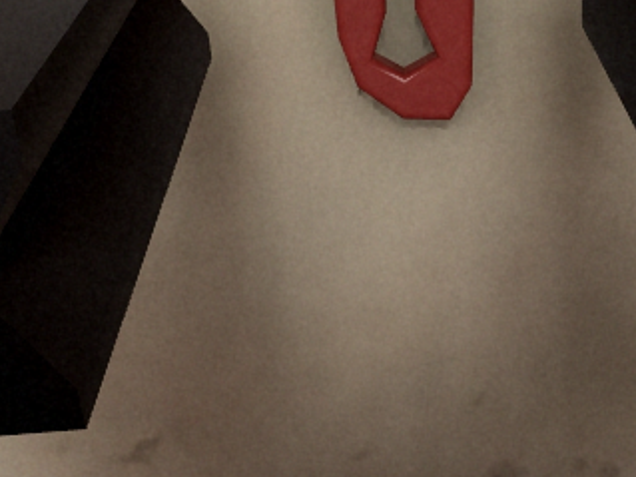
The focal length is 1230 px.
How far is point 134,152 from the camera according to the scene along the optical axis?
9.8 cm

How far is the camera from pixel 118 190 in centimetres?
9.1

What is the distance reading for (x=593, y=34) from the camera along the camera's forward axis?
4.82 inches

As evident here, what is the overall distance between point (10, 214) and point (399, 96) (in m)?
0.10

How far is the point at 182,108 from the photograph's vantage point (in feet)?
0.37

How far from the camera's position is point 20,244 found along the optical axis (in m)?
0.08

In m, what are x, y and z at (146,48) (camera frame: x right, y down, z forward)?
(-0.016, -0.017, 0.113)

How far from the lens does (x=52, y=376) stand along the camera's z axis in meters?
0.07

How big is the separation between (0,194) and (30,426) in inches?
0.59

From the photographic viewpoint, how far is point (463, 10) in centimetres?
16.6

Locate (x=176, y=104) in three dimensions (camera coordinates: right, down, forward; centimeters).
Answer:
(-1.3, -1.2, 11.1)

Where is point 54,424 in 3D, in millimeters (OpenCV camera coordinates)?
(-15, 11, 73)

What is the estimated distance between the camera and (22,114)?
2.60 inches

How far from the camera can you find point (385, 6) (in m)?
0.17
